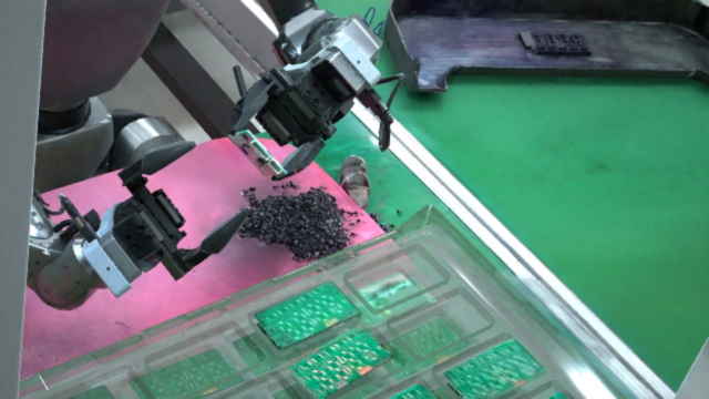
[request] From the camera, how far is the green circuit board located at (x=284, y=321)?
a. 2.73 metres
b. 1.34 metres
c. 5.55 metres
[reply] b. 1.34 metres
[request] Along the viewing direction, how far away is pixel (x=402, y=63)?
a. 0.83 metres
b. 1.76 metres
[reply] b. 1.76 metres
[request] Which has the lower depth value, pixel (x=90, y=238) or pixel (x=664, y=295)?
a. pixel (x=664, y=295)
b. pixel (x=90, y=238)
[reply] b. pixel (x=90, y=238)
